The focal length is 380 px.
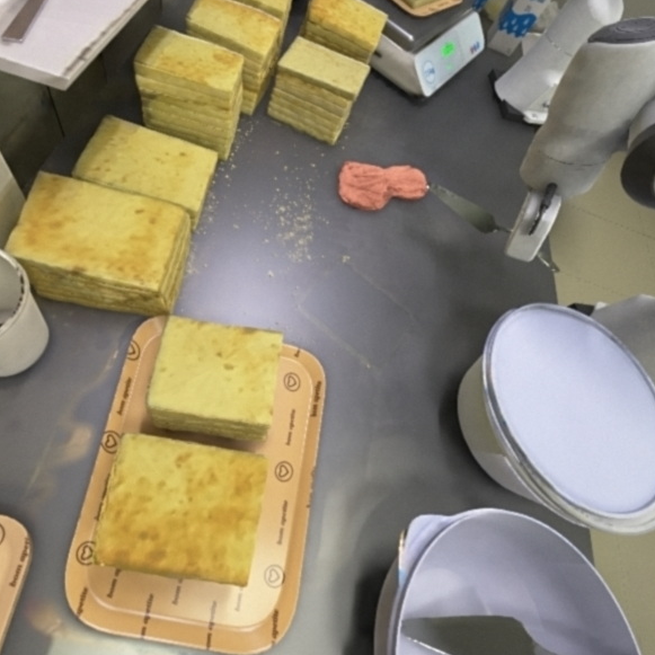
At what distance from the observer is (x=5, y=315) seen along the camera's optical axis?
0.433 meters

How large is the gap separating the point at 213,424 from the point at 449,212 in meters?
0.602

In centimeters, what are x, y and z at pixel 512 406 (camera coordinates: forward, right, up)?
(48.9, 21.3, -8.9)

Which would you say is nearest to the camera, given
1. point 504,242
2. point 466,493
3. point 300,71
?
point 466,493

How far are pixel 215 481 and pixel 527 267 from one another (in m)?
0.690

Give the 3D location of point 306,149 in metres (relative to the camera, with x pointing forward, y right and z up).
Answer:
(0.707, -0.044, 0.344)

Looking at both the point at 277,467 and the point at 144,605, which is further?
the point at 277,467

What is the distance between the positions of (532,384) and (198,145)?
58.5 centimetres

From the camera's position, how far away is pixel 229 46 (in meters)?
0.580

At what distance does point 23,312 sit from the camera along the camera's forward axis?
0.335m

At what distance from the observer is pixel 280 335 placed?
18.09 inches

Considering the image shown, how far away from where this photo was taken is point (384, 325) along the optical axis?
0.620 m

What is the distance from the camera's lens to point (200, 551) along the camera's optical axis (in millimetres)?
344

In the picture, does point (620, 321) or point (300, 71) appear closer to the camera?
point (300, 71)

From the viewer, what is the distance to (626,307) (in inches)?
27.55

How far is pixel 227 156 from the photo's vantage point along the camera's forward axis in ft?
2.048

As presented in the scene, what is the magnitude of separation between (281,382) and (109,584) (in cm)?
27.5

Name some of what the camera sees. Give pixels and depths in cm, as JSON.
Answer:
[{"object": "round container", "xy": [581, 384], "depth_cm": 53.7}, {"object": "silver cake server", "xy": [478, 215], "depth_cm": 64.1}]
